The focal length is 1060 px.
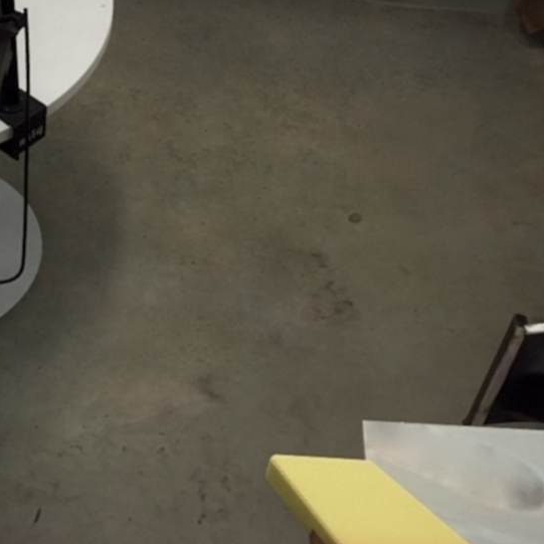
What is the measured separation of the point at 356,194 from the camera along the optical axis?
2800 millimetres

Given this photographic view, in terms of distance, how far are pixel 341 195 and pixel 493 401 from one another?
120.0 cm

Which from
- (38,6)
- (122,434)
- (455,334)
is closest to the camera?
(38,6)

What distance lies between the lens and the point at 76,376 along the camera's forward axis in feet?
7.57

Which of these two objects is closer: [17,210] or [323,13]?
[17,210]

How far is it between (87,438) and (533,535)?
1098 millimetres

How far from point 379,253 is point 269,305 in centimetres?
34.0

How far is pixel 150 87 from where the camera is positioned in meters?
2.96

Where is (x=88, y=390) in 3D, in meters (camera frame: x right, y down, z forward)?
(-0.399, 0.258, 2.287)

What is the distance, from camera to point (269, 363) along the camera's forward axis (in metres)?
2.40

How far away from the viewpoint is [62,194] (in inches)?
104.40

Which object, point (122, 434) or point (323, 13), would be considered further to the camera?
point (323, 13)

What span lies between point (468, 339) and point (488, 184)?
1.796 feet

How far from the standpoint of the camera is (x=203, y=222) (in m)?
2.66

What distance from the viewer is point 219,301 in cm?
250.2

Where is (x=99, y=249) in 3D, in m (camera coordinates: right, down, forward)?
(-0.417, -0.053, 2.552)

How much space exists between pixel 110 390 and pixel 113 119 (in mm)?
872

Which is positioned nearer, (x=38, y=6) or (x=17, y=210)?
(x=38, y=6)

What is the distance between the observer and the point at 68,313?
7.924 feet

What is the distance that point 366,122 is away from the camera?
2.99 m

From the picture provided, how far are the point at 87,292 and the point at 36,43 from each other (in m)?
0.72

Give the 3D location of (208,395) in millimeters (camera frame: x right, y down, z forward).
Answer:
(-140, 273, 2324)

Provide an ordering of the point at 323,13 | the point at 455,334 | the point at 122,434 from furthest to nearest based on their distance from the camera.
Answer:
the point at 323,13
the point at 455,334
the point at 122,434
